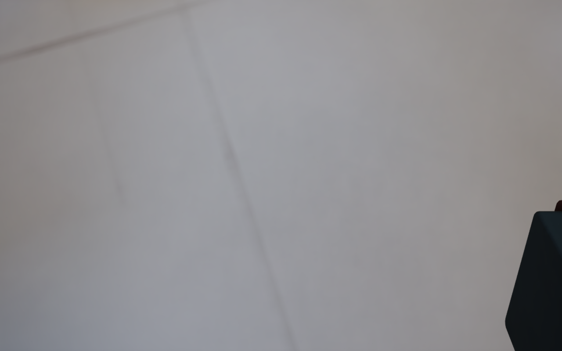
**Find the depth of point <527, 249>.
a: 7.8 cm b: 5.0 cm c: 12.2 cm**
a

**How much distance separates the camera from point <515, 299>?
a: 8.2 cm b: 65.0 cm c: 32.6 cm d: 16.4 cm**
a

**In this picture, how far from the camera is point <526, 303>?
a: 7.8 cm b: 18.0 cm c: 11.9 cm d: 27.4 cm**
a

**Judging from the image, how far is point <527, 249> from point <530, 238> in cm?**
0.2 cm

**Tell me the distance from the viewpoint to point <532, 283>.
a: 10.8 cm b: 7.6 cm**
b

